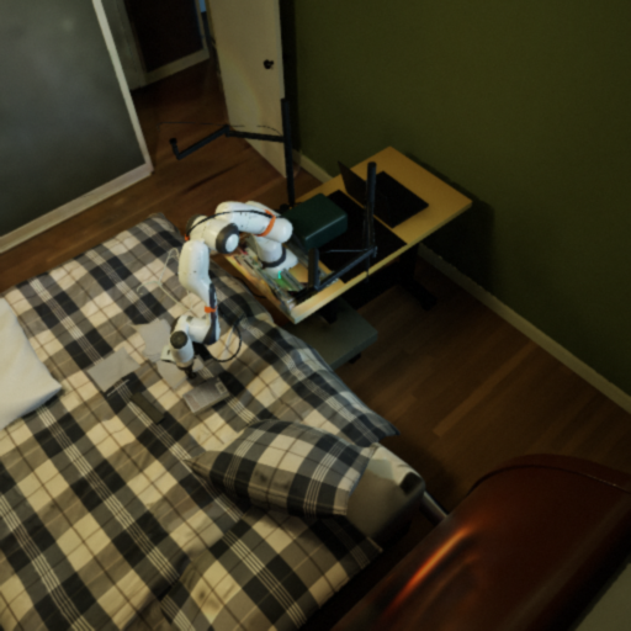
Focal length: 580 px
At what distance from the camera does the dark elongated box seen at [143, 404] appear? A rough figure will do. Roughly 8 ft
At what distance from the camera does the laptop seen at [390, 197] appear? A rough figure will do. Roughly 10 ft
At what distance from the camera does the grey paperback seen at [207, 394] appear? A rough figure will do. Roughly 8 ft
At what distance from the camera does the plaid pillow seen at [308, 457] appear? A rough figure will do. Roughly 7 ft
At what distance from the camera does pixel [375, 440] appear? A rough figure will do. Roughly 8 ft
